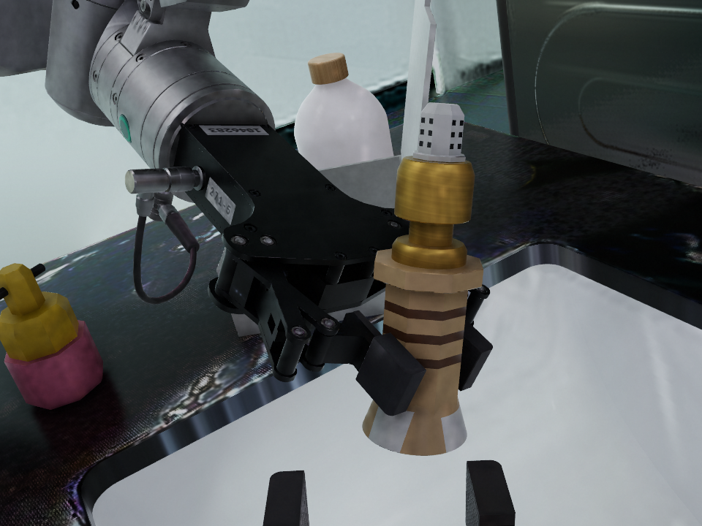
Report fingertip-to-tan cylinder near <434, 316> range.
7.2 cm

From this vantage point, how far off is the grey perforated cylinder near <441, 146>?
21.7 cm

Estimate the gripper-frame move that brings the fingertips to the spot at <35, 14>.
Left by 18.5 cm, up by 8.9 cm and forward by 30.7 cm

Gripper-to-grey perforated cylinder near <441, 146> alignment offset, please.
Right by 2.0 cm and up by 6.5 cm

